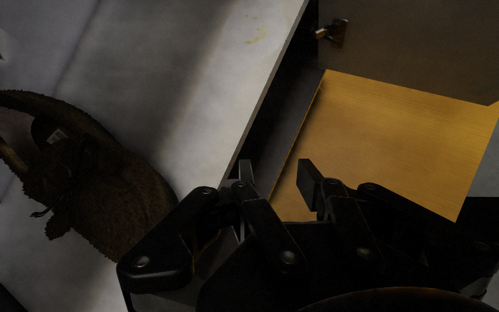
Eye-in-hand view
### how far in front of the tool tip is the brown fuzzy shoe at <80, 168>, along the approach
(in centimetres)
Something like 3.5 cm.

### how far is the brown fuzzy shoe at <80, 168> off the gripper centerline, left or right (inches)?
Just about 6.4 in to the left.

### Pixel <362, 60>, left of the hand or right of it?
Right.

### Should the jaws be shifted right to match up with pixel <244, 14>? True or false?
false

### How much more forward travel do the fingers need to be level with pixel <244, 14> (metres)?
0.149 m more.

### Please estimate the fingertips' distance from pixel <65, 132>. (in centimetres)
Close to 25.3 cm.

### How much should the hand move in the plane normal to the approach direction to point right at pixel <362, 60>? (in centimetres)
Move the gripper 17.7 cm to the right and 8.0 cm up.

